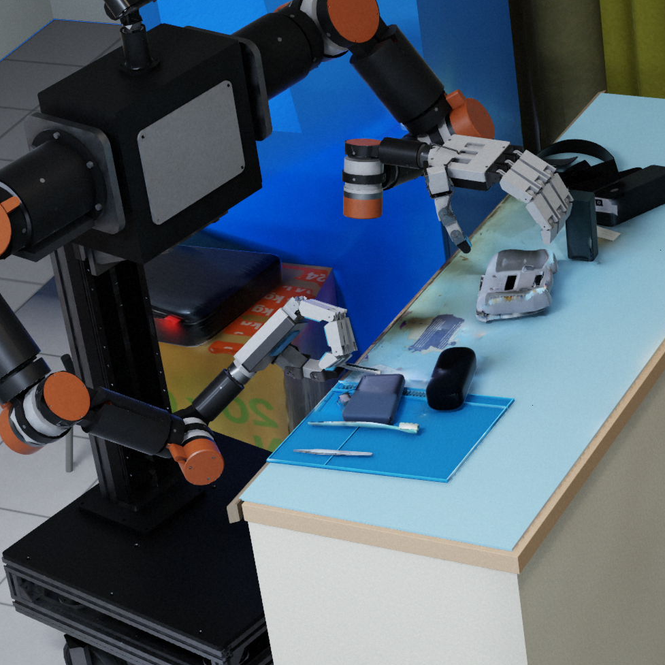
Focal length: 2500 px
**At what distance from the camera does pixel (152, 109) appear?**
4.08 meters

**Tell me the distance from the camera to the green toothbrush located at (402, 426).**
3.92 meters

**What distance separates the black rounded case located at (438, 393) from the camera?**
3.96 meters

**Give the depth of pixel (252, 90) relative to the camera.**
4.28 meters

**Is pixel (128, 582) nearer than 10 meters to the camera or not? Write 1 for yes and 0 for no.**
1

**Pixel (642, 455) closer than 5 meters to the lens? Write 1 for yes and 0 for no.**
1

**Give me the depth of pixel (147, 580).**
4.55 meters

**Give me the range from the camera to pixel (266, 50).**
4.32 meters

